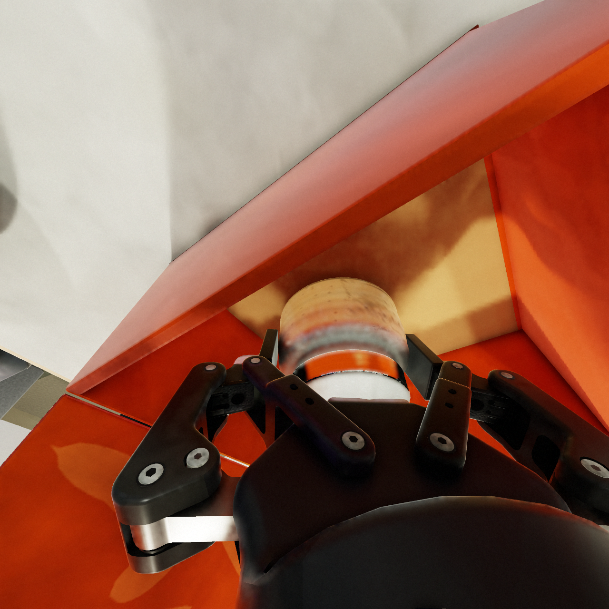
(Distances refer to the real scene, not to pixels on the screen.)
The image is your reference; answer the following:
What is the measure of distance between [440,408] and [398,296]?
0.118m

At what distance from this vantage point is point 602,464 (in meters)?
0.068

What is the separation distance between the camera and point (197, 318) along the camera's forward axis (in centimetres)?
7.3

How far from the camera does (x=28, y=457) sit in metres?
0.092

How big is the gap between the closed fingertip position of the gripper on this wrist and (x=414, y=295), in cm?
6.8

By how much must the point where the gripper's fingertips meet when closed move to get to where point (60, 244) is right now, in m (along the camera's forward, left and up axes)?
(0.003, 0.192, 0.064)

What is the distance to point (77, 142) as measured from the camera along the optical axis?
0.131 m

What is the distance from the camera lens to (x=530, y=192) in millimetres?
109

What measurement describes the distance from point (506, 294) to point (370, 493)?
0.621 feet

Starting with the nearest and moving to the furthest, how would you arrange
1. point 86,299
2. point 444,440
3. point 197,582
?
point 444,440, point 197,582, point 86,299

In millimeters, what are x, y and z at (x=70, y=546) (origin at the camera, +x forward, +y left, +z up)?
(96, 90, -93)

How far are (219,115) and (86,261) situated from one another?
5.66 inches

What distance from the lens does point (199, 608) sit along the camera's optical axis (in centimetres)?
12.4

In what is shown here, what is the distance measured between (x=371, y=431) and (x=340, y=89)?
0.143 meters

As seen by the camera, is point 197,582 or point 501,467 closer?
point 501,467

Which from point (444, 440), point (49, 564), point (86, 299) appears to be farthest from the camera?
point (86, 299)

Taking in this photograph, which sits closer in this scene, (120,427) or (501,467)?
(501,467)

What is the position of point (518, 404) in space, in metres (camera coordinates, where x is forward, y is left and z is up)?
(0.110, -0.094, -0.044)

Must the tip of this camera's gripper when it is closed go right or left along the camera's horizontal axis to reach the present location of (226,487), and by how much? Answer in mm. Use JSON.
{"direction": "left", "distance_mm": 44}

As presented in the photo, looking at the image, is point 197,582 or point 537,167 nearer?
point 537,167

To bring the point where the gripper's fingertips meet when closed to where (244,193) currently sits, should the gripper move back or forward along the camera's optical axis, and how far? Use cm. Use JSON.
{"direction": "back", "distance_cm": 2.4}

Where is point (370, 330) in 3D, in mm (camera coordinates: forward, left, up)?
(125, -33, -13)

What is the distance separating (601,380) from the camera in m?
0.124

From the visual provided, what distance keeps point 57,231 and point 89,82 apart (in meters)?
0.099

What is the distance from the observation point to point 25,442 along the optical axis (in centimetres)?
9.3

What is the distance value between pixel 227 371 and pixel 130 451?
59 mm

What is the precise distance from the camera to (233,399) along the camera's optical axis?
0.355 ft
